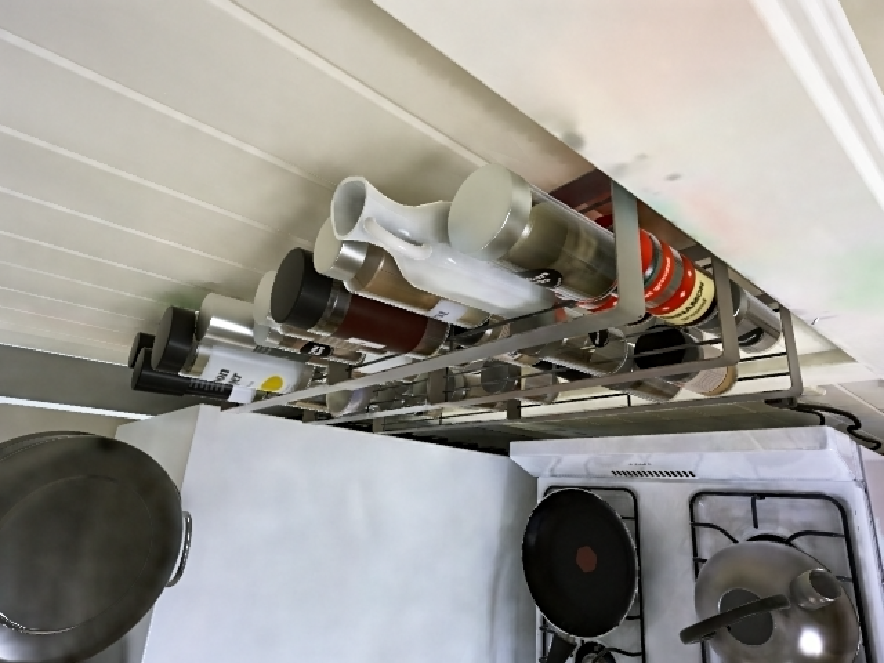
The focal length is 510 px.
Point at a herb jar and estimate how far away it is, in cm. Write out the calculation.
Position in the image: (515, 242)
Opposite edges: (518, 275), (556, 199)
Size in the image = √((556 - 518)² + (275 - 199)²) = 85 px
Real size ≈ 4.1 cm
Distance from the camera = focal length · real size / size in the image = 510 · 4.1 / 85 = 24.6 cm
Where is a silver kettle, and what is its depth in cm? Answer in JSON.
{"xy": [746, 580], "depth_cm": 69.4}
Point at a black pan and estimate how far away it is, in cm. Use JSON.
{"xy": [596, 594], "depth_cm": 98.1}
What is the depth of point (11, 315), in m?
0.627
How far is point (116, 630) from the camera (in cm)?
54.5
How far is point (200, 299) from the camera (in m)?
0.536
